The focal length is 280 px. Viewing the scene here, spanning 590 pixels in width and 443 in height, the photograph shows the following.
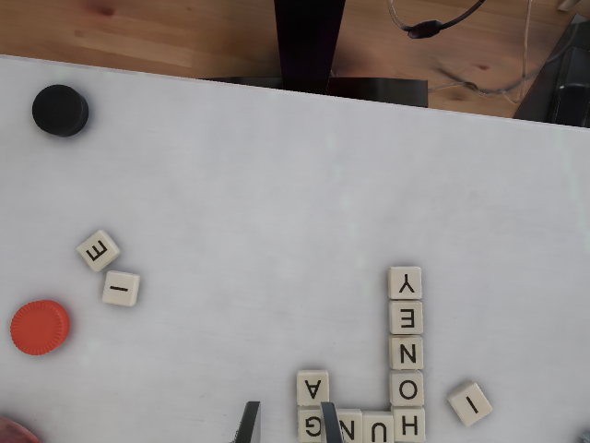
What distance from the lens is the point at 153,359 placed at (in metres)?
0.172

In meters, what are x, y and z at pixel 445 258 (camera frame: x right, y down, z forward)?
(0.095, 0.023, 0.173)

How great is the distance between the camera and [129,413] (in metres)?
0.170

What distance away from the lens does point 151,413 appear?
6.70 inches

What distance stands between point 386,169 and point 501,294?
10.6 centimetres

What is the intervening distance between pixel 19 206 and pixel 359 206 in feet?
0.715

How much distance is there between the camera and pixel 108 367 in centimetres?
17.2

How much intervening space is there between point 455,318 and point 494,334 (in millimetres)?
25

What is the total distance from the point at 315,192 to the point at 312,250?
3.7 centimetres

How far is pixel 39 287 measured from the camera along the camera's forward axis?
0.174m

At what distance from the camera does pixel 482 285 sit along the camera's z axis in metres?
0.172

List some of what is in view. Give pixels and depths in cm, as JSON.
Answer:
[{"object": "black disc", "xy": [72, 109], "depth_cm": 17.3}, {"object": "red disc", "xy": [33, 319], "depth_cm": 16.7}, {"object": "tile", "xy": [314, 389], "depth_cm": 16.5}]

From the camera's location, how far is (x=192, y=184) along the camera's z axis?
0.177m

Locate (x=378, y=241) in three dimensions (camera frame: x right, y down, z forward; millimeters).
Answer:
(53, 13, 174)

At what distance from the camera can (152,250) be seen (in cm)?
17.5
